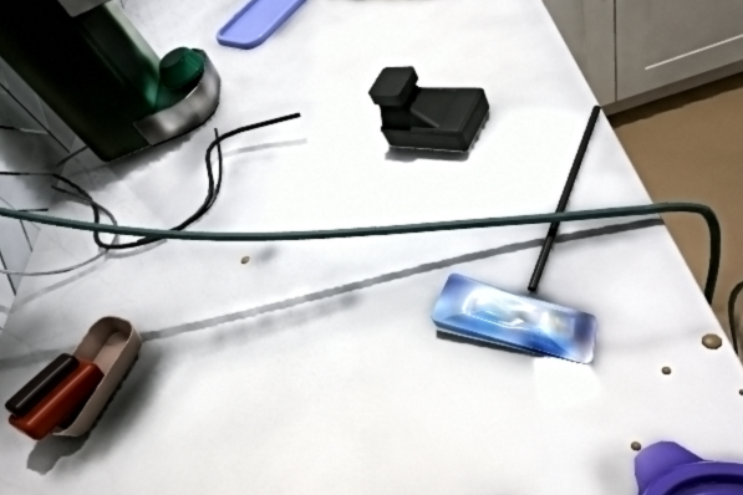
<question>Tell me how long the shiny blue block is, end to end. Report lengths in centimetres. Tell me briefly.</question>
<answer>close to 11.4 cm</answer>
<question>Which is nearer to the camera, would you say: the black charger at (415,118) or the shiny blue block? Tell me briefly.</question>
<answer>That's the shiny blue block.</answer>
<question>Determine whether the shiny blue block is narrower than 7 cm.</question>
<answer>Yes.</answer>
<question>The thin black rod at (565,198) — depth? Report lengths in centimetres. Tell me briefly.</question>
<answer>Looks like 45.5 cm.</answer>
<question>Q: distance between the shiny blue block at (524,316) and the coffee maker at (66,47)? Report lengths in centimetres. Tell me briefly.</question>
<answer>The distance is about 57.8 cm.</answer>
